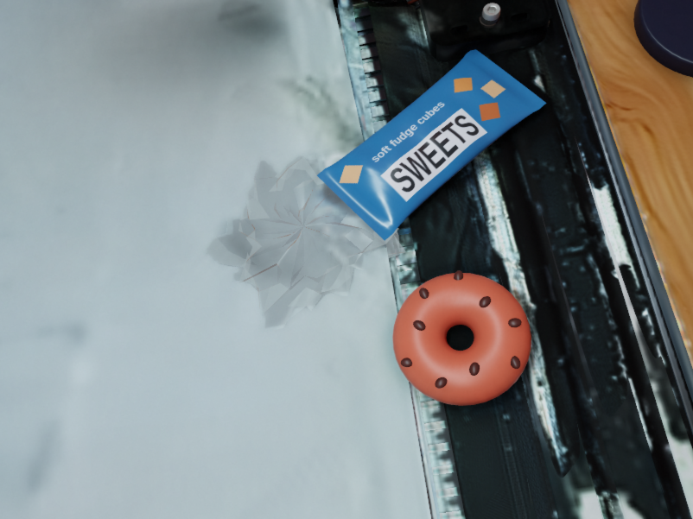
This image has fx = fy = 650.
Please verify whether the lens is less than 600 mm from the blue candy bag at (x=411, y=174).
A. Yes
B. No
A
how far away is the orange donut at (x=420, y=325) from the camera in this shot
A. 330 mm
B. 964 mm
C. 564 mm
A
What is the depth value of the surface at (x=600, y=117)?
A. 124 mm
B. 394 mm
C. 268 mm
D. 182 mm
B
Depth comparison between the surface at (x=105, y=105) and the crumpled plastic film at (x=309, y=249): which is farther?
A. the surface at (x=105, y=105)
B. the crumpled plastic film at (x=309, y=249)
A
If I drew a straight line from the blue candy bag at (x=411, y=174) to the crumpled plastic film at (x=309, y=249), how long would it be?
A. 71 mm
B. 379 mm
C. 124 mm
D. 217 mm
A
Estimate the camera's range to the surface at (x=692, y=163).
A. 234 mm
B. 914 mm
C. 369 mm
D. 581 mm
C
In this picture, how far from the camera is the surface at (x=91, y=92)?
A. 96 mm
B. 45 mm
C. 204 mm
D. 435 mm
D
